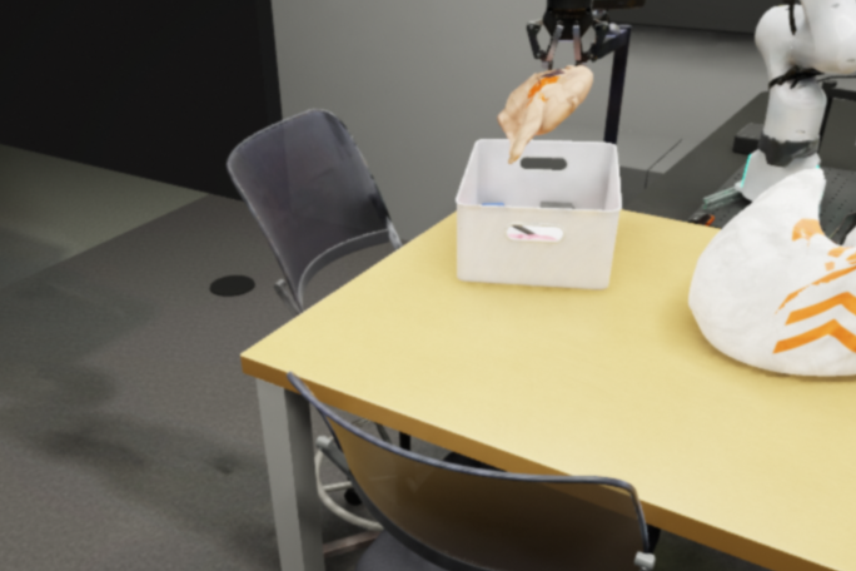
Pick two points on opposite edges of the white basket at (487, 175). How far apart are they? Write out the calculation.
True span ≈ 27.9 cm
Edge pixels: (456, 207), (619, 217)
Span in pixels = √((619 − 456)² + (217 − 207)²) = 163 px
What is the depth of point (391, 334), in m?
1.399
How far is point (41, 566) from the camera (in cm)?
236.7
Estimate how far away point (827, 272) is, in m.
1.191
